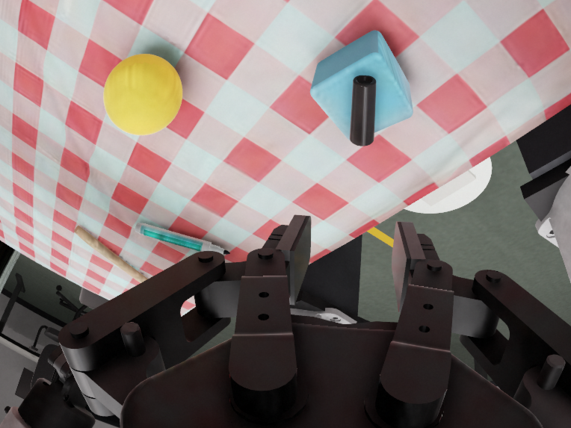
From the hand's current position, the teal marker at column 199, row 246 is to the left.
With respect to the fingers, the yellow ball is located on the left.
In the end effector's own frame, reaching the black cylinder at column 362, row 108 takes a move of 3 mm right, 50 mm up and 83 mm forward.
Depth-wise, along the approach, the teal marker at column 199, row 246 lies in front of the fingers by 236 mm.
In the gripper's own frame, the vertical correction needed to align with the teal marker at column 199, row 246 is 126 mm down.
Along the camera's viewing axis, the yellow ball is 220 mm out.
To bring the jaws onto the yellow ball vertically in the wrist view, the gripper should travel 65 mm up.
